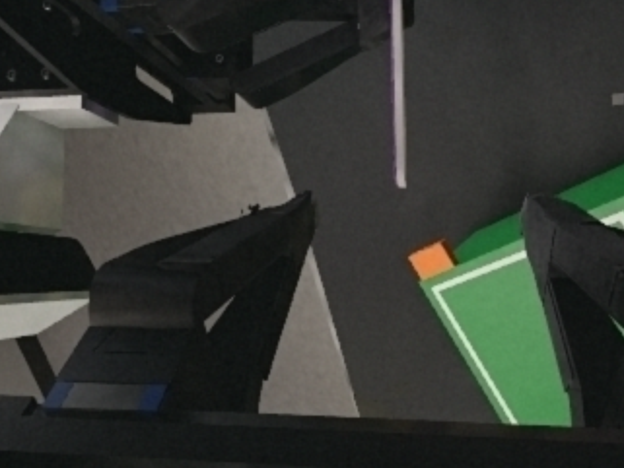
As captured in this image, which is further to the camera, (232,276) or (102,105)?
(102,105)

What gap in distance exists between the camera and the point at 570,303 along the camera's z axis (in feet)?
0.437

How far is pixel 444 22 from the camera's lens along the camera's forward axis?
39.8cm

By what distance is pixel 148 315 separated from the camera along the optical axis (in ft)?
0.345

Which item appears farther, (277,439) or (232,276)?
(232,276)

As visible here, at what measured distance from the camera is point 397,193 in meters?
0.482

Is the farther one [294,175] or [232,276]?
[294,175]

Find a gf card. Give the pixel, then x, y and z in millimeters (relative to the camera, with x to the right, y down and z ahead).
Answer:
(401, 150), at (30, -27, 184)

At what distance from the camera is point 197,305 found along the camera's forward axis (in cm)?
10.5

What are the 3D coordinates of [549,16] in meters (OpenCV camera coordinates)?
(0.150, -0.137, 0.351)

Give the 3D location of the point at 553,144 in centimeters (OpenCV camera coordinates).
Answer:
(16.5, -6.1, 38.0)

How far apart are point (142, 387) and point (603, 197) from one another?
280 millimetres

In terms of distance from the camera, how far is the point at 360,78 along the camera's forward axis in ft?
1.516

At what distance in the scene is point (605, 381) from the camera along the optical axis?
0.119 m

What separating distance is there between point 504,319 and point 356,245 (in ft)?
0.666

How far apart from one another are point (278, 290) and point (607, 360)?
3.09 inches

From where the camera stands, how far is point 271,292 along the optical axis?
0.148 metres

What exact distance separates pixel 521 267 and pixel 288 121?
0.274 m
